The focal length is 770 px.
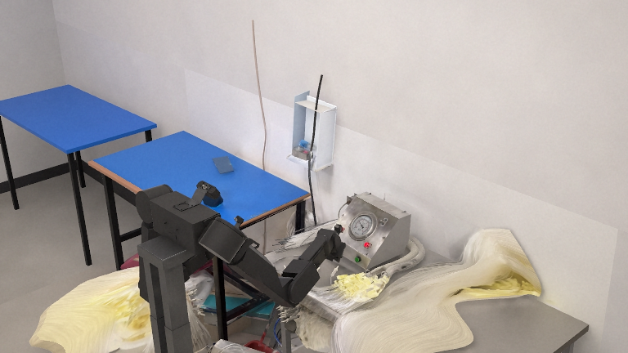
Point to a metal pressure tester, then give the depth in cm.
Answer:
(371, 218), 314.7 cm

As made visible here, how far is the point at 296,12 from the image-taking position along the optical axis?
3.501m

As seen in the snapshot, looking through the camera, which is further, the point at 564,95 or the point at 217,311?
the point at 217,311

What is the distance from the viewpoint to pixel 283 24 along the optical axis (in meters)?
3.600

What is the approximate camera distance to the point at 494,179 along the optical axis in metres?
2.883

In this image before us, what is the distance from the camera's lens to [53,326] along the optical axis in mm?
3594

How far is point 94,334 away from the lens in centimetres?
344.6

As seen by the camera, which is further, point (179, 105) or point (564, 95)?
point (179, 105)

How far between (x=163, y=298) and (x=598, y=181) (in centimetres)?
150.3

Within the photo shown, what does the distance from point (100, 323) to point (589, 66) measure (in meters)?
2.321

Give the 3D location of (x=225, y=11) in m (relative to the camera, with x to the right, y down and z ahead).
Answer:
(-0.454, -0.847, 3.941)

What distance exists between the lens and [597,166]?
252.8cm

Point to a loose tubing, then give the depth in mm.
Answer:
(300,242), 3313 mm

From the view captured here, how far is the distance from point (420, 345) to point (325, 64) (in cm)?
139.8

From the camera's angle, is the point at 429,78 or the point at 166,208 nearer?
the point at 166,208

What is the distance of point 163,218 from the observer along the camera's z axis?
2627 millimetres

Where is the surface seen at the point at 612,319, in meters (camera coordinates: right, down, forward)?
(1.030, 0.495, 2.655)

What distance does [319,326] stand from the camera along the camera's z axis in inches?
111.85

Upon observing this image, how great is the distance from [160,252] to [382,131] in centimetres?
116.7
